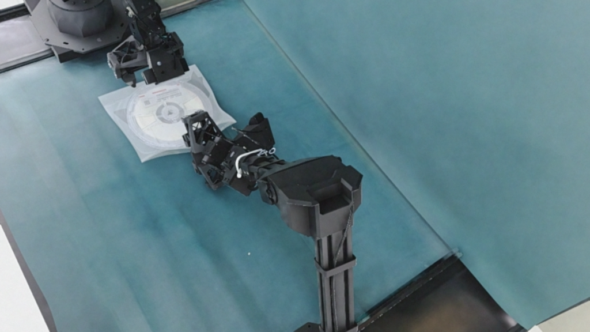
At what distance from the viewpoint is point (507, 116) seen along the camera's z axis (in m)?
0.812

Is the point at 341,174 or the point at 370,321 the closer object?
the point at 341,174

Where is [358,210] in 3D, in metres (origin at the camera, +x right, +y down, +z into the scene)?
(0.130, 0.091, 1.068)

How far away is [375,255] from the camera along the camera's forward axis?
1.021 metres

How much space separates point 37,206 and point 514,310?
2.998ft

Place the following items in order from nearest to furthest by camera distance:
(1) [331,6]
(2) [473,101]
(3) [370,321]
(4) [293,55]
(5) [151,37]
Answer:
(2) [473,101] → (3) [370,321] → (5) [151,37] → (1) [331,6] → (4) [293,55]

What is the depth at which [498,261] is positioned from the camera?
97.2cm

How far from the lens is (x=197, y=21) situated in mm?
1276

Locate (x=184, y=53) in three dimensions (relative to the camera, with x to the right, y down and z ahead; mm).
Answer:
(-259, -264, 1215)

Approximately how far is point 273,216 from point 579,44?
60.5 cm

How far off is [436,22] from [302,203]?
463mm

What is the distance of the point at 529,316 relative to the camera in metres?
0.957

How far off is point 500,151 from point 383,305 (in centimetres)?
34.5

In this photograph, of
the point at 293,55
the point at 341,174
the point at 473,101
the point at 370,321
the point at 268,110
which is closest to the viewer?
the point at 341,174

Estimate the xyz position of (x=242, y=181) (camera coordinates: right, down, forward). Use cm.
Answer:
(-8.1, 2.4, 80.2)

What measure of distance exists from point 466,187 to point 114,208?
2.177ft

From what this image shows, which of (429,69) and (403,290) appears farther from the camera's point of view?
(403,290)

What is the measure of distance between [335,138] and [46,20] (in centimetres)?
69.0

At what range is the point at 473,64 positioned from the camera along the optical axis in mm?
823

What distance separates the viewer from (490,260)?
38.87 inches

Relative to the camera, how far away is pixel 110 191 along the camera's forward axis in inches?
39.48

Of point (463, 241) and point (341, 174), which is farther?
point (463, 241)

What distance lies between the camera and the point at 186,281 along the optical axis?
93.5cm
